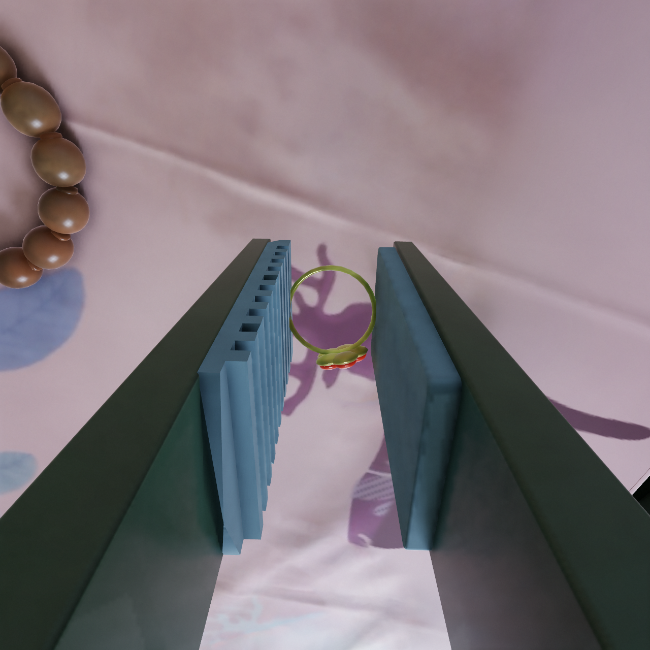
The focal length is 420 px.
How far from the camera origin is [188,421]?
34 millimetres

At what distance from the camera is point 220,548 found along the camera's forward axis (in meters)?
0.045

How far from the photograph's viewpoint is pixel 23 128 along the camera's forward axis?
13.7 centimetres

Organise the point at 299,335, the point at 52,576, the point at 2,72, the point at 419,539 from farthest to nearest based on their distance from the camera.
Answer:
1. the point at 2,72
2. the point at 299,335
3. the point at 419,539
4. the point at 52,576

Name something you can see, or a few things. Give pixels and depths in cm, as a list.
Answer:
- brown wooden bead bracelet (34, 114): 13.4 cm

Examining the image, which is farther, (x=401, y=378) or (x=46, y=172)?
(x=46, y=172)

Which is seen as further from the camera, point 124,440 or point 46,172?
point 46,172

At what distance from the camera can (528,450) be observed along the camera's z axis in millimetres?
28

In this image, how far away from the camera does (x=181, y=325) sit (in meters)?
0.044

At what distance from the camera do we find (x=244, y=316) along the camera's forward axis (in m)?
0.047

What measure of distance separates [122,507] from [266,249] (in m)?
0.053

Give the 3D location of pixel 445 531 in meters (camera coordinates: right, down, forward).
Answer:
(0.012, 0.020, 0.041)

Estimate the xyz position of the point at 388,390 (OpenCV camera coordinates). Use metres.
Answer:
(0.009, 0.009, 0.060)

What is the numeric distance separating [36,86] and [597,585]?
0.182 metres

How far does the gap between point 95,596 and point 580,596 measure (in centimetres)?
2.3

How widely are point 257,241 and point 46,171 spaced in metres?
0.111

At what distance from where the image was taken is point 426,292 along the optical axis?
2.14 inches

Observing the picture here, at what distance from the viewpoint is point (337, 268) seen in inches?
3.03
